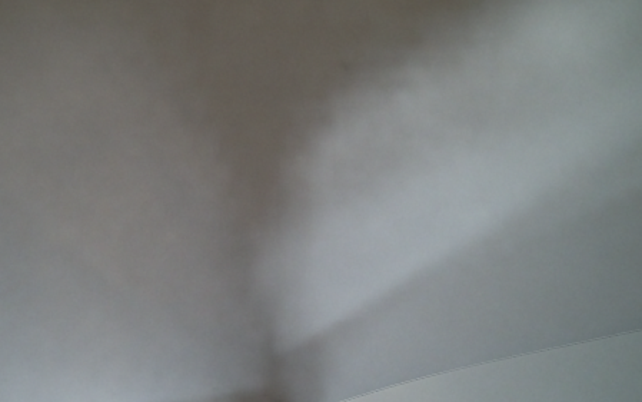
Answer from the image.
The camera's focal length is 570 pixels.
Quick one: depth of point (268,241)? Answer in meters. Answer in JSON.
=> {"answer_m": 0.061}
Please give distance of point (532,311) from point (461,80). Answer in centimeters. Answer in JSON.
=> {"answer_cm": 3.7}
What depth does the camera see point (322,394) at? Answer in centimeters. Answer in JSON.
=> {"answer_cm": 8.9}
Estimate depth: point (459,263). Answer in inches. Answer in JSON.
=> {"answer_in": 2.6}
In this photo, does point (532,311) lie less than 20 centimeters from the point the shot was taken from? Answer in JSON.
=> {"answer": true}
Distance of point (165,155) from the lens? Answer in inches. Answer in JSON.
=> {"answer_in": 2.1}
